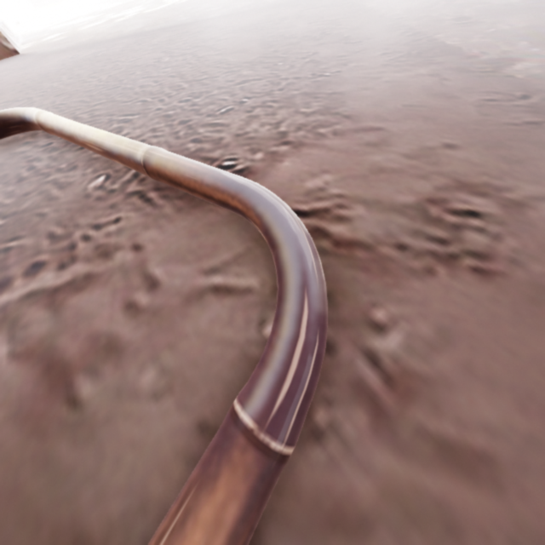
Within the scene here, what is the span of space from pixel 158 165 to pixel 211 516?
16.6cm

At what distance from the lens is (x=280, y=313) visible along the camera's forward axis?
0.07m

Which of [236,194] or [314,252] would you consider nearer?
[314,252]

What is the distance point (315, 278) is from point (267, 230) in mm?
34

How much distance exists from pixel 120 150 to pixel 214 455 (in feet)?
0.65

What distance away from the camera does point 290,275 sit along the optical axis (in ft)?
0.23

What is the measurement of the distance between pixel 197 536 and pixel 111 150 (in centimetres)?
22.0

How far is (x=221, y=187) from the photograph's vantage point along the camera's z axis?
0.337 ft

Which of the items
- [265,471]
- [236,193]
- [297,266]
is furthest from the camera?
[236,193]

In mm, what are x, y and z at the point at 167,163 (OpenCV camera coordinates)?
(-70, -72, 119)

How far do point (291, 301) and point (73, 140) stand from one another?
0.890ft

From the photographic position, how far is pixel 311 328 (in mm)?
60

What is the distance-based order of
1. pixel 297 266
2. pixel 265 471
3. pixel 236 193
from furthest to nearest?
1. pixel 236 193
2. pixel 297 266
3. pixel 265 471

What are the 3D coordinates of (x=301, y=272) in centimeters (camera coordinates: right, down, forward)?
(1.1, 0.0, 6.9)

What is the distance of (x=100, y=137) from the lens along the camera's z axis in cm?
15.0

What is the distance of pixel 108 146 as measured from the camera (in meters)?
0.14

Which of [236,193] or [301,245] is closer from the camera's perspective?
[301,245]

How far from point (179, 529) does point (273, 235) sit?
91 mm

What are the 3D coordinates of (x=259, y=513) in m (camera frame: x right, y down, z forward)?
(-0.003, 0.061, 0.045)

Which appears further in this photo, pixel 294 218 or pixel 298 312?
pixel 294 218

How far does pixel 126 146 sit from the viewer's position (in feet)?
0.45

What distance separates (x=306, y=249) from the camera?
75mm

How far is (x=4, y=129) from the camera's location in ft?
0.73
